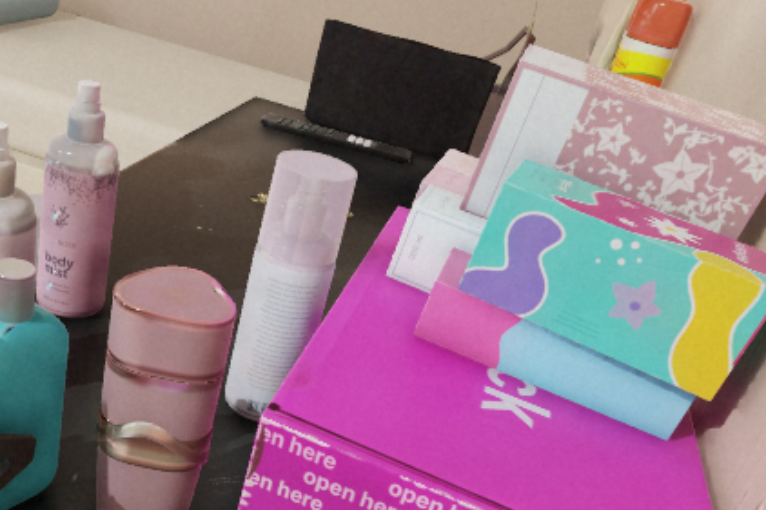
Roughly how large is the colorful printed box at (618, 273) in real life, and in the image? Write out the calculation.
Real span ≈ 13.9 cm
Edge pixels: (488, 216), (754, 334)
Span in pixels = √((754 − 488)² + (334 − 216)²) = 291 px
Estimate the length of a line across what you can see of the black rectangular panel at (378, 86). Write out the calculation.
Real span ≈ 25.1 cm
Edge pixels: (314, 69), (482, 114)
Span in pixels = √((482 − 314)² + (114 − 69)²) = 174 px
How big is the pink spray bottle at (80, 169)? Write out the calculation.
Real span ≈ 17.1 cm
Edge pixels: (71, 317), (87, 80)
Span in pixels = √((87 − 71)² + (317 − 80)²) = 238 px
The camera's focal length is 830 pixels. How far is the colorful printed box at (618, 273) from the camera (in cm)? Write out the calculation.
Depth = focal length × real span ÷ span in pixels = 830 × 13.9 ÷ 291 = 39.6 cm
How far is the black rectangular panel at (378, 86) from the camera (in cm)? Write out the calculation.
Depth = focal length × real span ÷ span in pixels = 830 × 25.1 ÷ 174 = 119.7 cm
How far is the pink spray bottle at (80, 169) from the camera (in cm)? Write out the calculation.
Depth = focal length × real span ÷ span in pixels = 830 × 17.1 ÷ 238 = 59.6 cm
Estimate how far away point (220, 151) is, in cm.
104.0
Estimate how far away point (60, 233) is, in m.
0.589
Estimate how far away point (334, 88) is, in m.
1.213
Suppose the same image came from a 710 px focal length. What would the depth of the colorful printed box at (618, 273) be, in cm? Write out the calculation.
Depth = focal length × real span ÷ span in pixels = 710 × 13.9 ÷ 291 = 33.9 cm
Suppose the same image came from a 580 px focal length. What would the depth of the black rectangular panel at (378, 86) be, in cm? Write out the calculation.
Depth = focal length × real span ÷ span in pixels = 580 × 25.1 ÷ 174 = 83.7 cm
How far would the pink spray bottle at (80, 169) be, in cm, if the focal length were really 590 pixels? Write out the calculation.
Depth = focal length × real span ÷ span in pixels = 590 × 17.1 ÷ 238 = 42.4 cm
